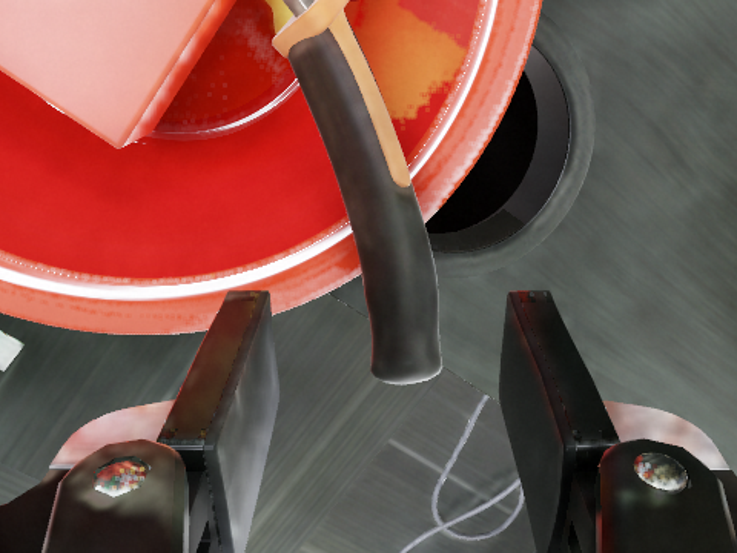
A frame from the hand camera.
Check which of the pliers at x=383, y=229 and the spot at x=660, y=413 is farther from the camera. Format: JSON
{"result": "pliers at x=383, y=229"}

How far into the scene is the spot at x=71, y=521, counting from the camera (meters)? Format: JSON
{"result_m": 0.061}

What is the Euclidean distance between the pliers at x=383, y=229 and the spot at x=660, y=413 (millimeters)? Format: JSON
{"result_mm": 73}

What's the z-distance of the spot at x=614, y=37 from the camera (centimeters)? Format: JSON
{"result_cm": 20.2}

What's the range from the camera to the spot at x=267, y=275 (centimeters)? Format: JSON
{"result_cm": 16.0}

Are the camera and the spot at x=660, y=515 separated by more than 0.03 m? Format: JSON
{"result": true}

